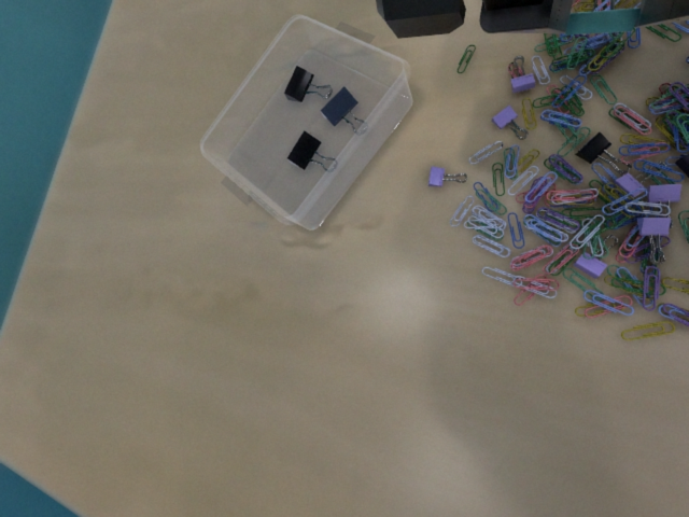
Query: What distance is the small purple binder clip at [434, 177] from the camera at?
(1) 41.7 inches (2) 80.8 inches (3) 21.5 inches (4) 11.1 inches
Result: 4
Query: Range to the clear plastic box at [304, 197]?
(1) 12.9 inches (2) 3.3 inches (3) 6.5 inches
Result: 1
Query: The teal binder clip at [596, 25] further away than the large black binder clip at [298, 81]?
(1) No (2) Yes
Result: 1
Query: Depth of point [676, 42] from the viewer?
(1) 9.6 inches (2) 31.8 inches (3) 17.5 inches (4) 5.3 inches
Result: 1
Query: What's the range from the camera to point [464, 248]?
(1) 10.5 inches (2) 5.2 inches (3) 14.9 inches (4) 7.4 inches
Result: 1
Query: What depth does the camera see point [566, 139] at?
(1) 10.1 inches (2) 6.6 inches (3) 4.3 inches
Result: 1
Query: Depth of point [509, 369] from the viewer?
(1) 18.6 inches (2) 9.4 inches
Result: 2
